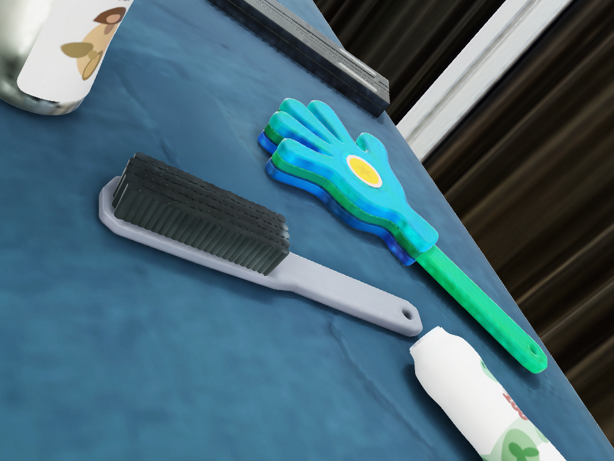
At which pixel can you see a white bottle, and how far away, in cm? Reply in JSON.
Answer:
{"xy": [466, 375], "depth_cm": 36.7}

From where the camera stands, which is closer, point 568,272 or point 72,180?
point 72,180

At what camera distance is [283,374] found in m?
0.33

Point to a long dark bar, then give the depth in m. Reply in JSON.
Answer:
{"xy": [362, 91], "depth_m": 0.639}

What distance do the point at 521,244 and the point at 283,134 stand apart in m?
0.47

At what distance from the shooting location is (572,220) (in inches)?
31.39

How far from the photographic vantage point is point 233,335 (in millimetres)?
329

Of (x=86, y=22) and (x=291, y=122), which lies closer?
(x=86, y=22)

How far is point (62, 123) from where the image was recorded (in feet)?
1.19

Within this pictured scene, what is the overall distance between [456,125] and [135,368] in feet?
2.15

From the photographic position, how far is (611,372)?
807 mm

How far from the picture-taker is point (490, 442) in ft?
1.18

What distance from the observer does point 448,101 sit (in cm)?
84.8

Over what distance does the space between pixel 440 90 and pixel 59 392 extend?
695 millimetres

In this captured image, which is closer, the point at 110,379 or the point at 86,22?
the point at 110,379

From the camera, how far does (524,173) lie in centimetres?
82.0

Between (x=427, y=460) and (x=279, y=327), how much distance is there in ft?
0.34

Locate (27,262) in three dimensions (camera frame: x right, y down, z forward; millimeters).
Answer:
(-117, 13, 285)

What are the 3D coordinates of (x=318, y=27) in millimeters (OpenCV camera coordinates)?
(13, -220, 742)
